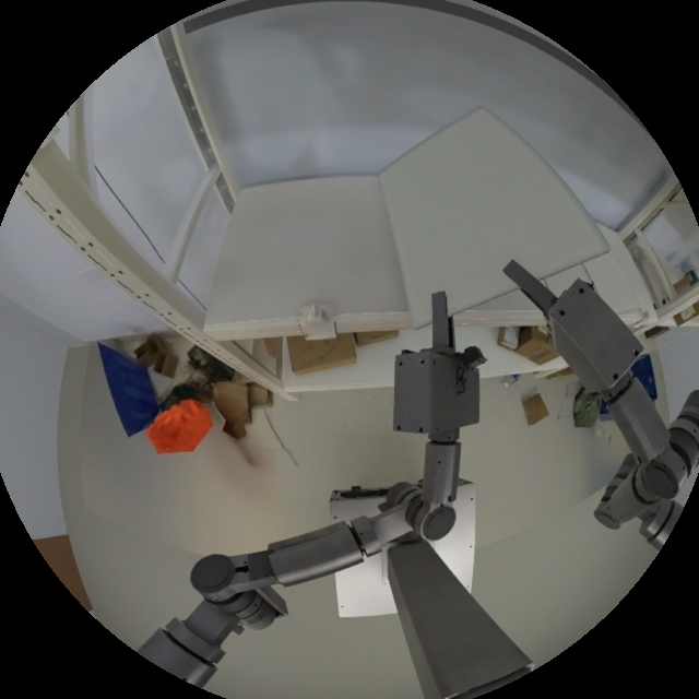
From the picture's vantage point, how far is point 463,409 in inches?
11.65

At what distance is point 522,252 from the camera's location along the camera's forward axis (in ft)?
0.812

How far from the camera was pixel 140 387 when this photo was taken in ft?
3.570

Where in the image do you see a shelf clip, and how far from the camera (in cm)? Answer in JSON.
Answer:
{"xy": [312, 326], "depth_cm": 39.3}

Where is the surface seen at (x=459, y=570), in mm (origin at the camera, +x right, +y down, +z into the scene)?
(407, 820, 631)

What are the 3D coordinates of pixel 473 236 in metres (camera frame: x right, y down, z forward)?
(0.172, -0.157, 0.302)

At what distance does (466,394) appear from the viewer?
1.009ft

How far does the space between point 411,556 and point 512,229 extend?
2.792 ft

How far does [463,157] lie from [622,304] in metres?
0.636

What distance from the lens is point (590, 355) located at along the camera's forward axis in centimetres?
13.2

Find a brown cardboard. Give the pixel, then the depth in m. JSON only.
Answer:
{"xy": [234, 398], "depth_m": 1.215}

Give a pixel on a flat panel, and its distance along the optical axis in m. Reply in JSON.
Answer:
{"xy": [464, 211], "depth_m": 0.315}

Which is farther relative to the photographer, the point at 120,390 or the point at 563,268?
the point at 120,390

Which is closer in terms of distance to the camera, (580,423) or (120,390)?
(120,390)

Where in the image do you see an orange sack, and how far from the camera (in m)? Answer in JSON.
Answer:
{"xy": [177, 421], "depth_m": 0.964}

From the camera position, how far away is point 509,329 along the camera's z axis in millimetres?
991

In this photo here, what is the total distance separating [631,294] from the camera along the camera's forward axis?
442mm

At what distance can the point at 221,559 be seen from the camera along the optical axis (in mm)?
243

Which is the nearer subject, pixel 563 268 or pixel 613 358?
pixel 613 358

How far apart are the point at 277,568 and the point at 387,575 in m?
0.687

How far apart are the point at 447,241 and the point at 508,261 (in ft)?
0.334
